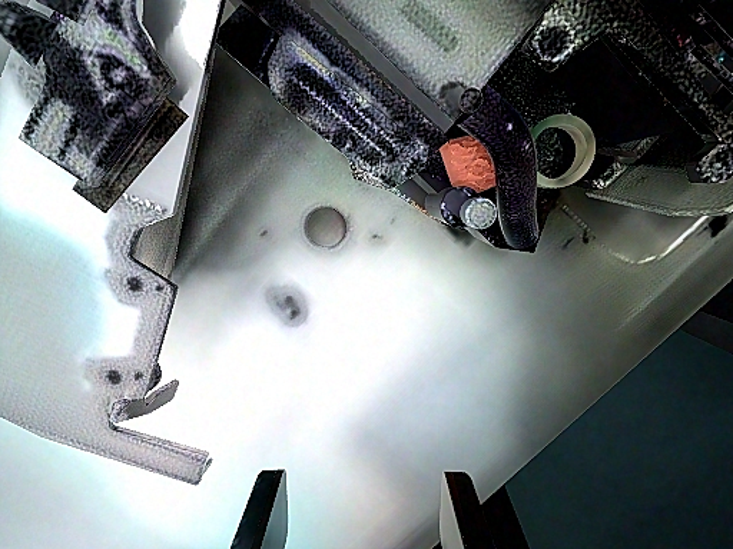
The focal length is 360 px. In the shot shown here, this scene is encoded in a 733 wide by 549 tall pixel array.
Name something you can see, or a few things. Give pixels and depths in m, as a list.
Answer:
- cream ring (580, 126): 0.166 m

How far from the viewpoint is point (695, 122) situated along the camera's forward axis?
123 millimetres

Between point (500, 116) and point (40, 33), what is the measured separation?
0.132 metres

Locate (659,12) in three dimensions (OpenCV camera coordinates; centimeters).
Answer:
(10.4, -9.4, 13.0)

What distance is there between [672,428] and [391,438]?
1.318 meters

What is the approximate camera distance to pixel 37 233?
5.18 inches

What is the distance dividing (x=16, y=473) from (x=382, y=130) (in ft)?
1.328

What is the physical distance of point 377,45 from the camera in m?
0.120

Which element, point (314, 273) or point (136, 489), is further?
point (136, 489)

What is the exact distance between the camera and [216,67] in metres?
0.227

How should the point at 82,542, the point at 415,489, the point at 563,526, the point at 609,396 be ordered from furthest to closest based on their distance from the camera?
the point at 563,526
the point at 609,396
the point at 82,542
the point at 415,489

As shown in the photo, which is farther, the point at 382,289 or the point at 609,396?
the point at 609,396

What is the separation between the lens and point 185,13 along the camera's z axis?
11.3 cm

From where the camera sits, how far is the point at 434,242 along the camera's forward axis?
0.793 ft

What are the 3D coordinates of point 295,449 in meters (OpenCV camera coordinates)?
(-0.055, 0.136, 0.282)

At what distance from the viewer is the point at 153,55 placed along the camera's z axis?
10.6 cm

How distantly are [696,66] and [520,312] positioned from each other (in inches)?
6.09

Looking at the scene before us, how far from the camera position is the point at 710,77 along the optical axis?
13.3cm
